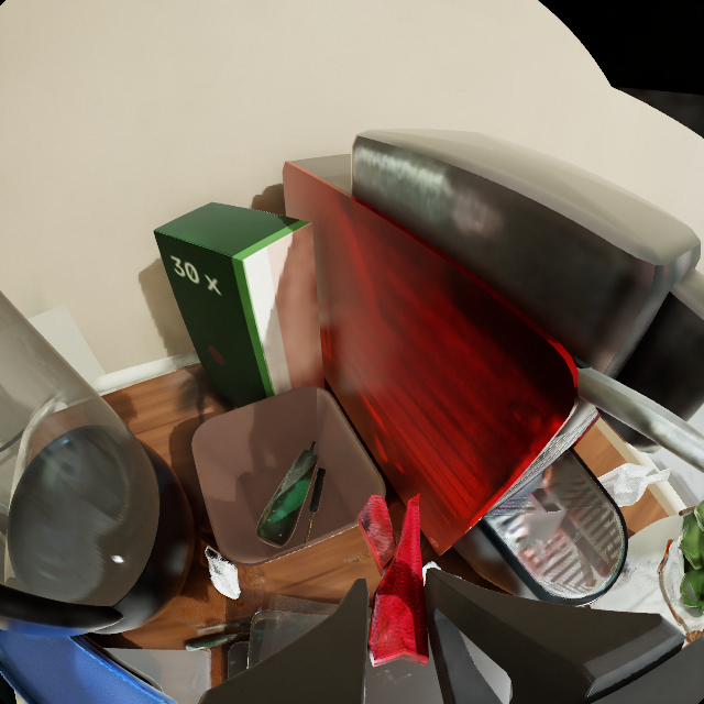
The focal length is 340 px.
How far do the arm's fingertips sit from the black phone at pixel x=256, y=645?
Roughly 4.6 in.

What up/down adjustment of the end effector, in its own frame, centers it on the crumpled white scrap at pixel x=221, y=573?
Down: 2.6 in.

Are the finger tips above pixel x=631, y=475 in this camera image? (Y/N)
N.

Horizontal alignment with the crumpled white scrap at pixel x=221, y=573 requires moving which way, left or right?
Left.

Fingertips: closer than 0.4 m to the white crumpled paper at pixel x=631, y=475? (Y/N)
Y.

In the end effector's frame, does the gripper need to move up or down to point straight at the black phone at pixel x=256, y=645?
Down.

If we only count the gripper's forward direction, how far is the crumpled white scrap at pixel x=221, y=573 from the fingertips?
Roughly 3.6 in.

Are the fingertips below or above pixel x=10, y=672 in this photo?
Above.

